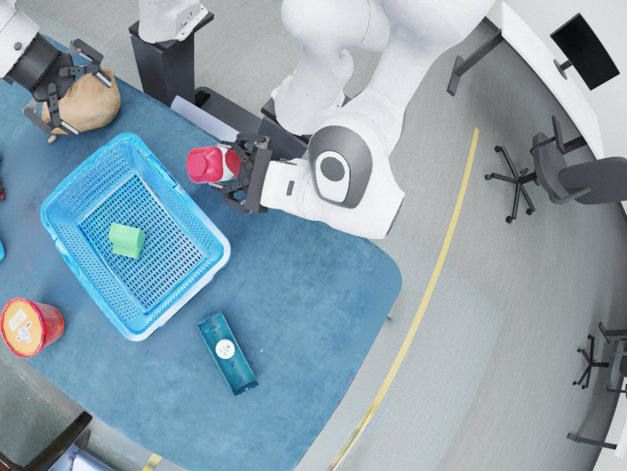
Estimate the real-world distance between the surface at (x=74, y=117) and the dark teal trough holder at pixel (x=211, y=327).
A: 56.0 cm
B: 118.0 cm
A: 56.0 cm

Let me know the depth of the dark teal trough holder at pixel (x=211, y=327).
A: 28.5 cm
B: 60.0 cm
B: 60.0 cm

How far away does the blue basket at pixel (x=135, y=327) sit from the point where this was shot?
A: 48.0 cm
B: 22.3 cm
A: 48.0 cm

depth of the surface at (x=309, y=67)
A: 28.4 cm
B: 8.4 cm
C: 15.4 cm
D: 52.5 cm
D: 52.5 cm

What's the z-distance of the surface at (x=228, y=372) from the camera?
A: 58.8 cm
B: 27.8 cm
A: 58.8 cm

